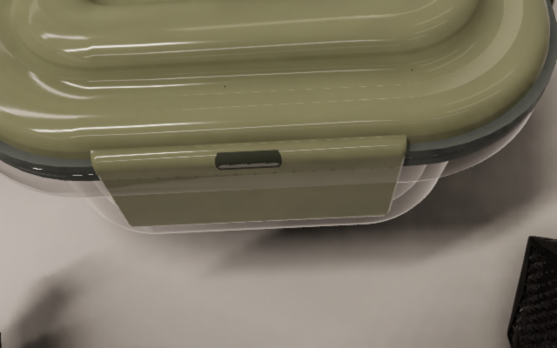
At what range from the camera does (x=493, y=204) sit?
0.15m

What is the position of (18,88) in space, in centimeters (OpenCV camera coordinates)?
(-4.0, -1.3, 9.9)

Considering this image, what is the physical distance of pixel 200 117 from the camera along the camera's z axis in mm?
94

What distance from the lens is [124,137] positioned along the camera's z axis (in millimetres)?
94

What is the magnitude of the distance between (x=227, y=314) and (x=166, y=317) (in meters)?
0.01

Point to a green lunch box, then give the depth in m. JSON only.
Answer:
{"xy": [61, 184], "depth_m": 0.099}

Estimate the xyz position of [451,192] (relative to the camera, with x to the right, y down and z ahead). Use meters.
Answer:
(0.040, 0.004, 0.148)

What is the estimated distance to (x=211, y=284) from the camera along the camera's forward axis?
5.50 inches

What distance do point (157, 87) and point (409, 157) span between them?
39 mm

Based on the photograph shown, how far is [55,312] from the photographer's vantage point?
138 mm

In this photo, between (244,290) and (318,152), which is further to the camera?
(244,290)

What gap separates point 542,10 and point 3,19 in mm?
88

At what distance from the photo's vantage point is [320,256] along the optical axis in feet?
0.47

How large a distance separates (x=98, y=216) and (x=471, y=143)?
0.295 feet

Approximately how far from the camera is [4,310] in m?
0.14

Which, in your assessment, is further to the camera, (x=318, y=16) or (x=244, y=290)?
(x=244, y=290)

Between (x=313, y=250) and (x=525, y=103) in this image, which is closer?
(x=525, y=103)

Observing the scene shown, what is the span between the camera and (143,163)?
0.10m
